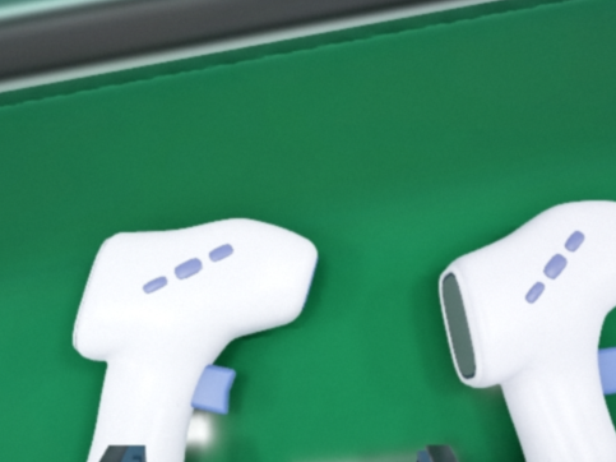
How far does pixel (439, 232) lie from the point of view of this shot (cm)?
I'd estimate 27.6 cm.
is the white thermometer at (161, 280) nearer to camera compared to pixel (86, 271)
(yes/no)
yes
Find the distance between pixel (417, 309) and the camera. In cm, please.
The depth is 26.5 cm.
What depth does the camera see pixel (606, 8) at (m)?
It's about 0.316 m away.
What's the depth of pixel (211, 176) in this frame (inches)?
It's roughly 11.1 in from the lens.
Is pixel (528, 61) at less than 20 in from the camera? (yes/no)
yes
